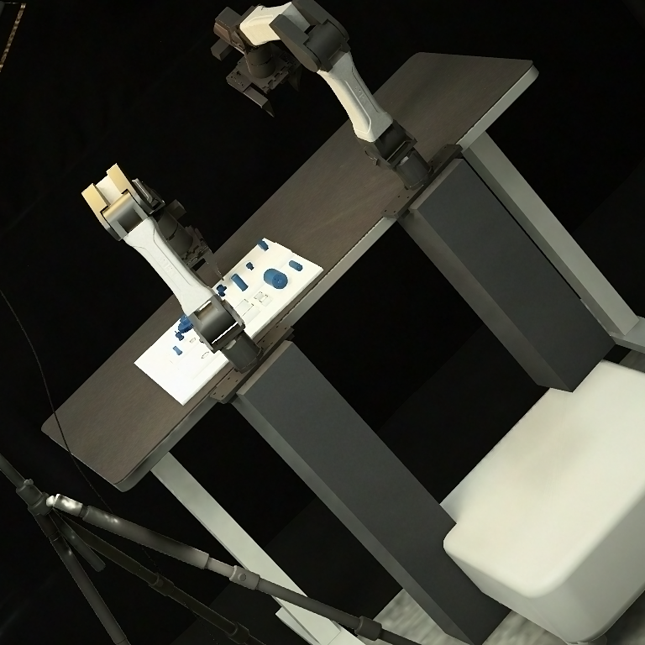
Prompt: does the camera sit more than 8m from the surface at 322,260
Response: No

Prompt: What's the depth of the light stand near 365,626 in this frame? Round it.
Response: 4.3m

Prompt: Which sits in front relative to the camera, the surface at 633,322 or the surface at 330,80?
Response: The surface at 330,80

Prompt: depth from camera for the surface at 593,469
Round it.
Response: 4.2m

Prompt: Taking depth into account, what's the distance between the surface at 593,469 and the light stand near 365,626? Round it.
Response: 0.5m

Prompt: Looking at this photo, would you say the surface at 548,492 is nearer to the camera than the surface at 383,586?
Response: Yes

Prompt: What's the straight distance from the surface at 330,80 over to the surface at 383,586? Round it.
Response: 1.2m

